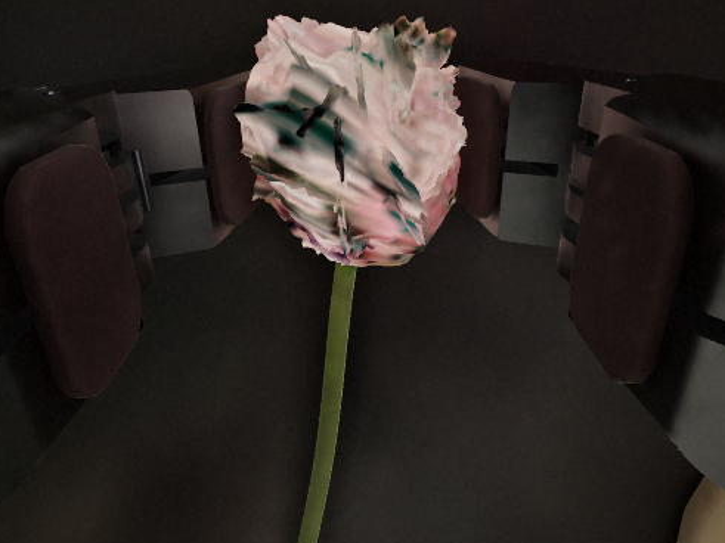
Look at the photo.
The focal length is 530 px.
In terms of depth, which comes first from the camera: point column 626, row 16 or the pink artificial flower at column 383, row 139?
the pink artificial flower at column 383, row 139
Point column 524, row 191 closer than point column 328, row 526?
yes
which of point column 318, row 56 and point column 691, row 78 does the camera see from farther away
point column 318, row 56
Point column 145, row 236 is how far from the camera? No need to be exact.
11 centimeters
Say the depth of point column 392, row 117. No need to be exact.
12 centimeters
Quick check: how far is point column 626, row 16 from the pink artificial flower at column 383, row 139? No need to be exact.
10 centimeters
